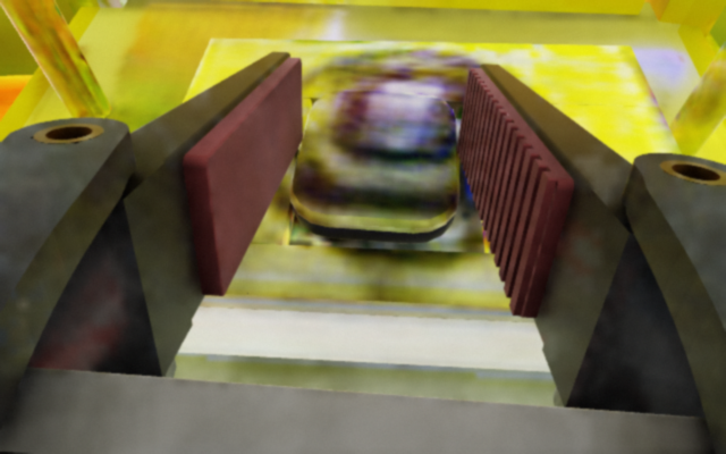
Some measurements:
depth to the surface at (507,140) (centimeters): 7.7
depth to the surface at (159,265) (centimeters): 5.3
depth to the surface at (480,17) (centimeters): 24.9
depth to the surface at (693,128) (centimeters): 18.4
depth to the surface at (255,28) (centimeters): 24.2
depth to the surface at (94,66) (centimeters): 22.6
